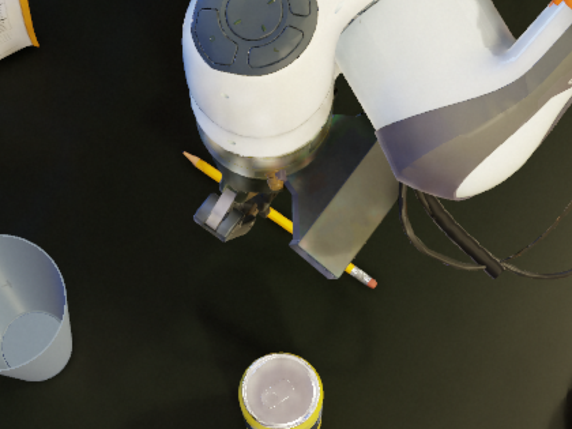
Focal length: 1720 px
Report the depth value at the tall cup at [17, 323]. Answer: Around 1.32 meters
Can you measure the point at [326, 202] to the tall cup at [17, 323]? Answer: Around 0.35 meters
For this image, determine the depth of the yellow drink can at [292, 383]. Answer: Around 1.17 meters
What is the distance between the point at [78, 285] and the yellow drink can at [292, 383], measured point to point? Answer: Around 0.24 meters
